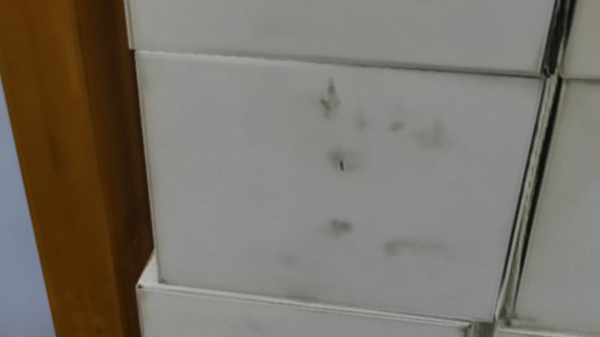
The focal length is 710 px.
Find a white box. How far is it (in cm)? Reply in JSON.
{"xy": [305, 138], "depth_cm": 51.9}
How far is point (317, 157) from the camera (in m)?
0.525
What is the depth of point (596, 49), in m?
0.451
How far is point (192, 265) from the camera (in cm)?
60.0
